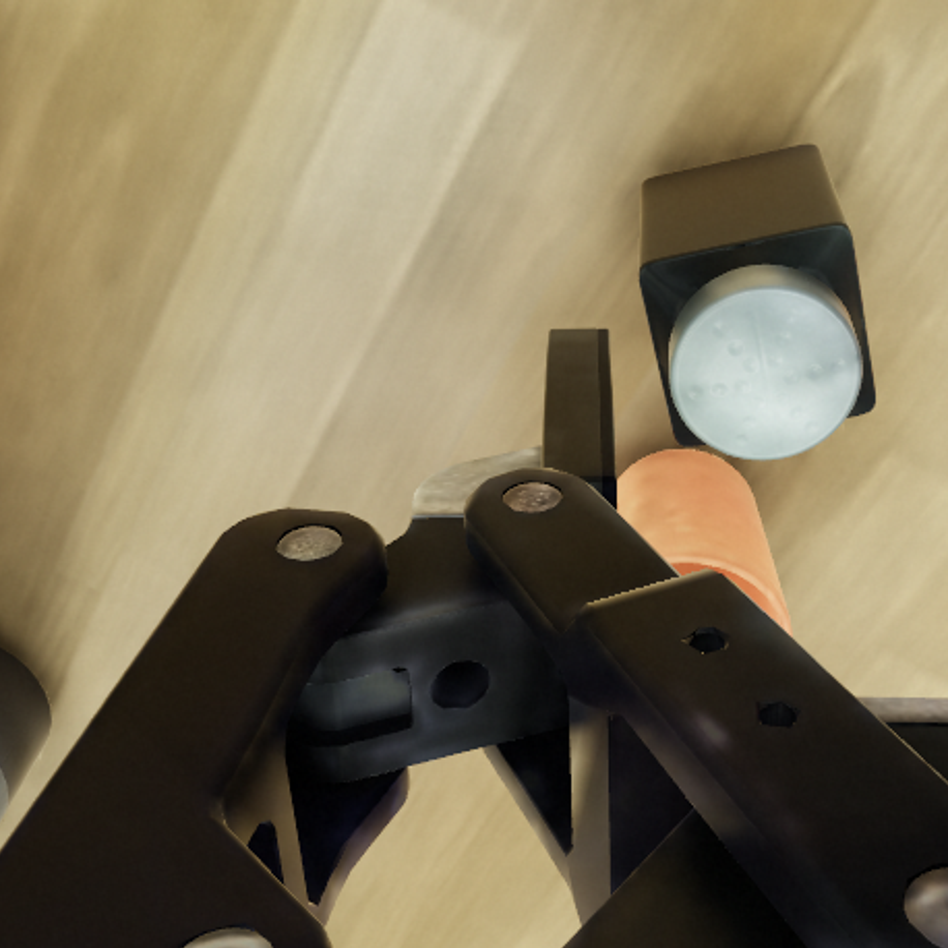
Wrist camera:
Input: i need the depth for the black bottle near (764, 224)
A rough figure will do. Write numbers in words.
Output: Twenty-four centimetres
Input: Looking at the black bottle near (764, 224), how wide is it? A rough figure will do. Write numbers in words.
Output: Four centimetres
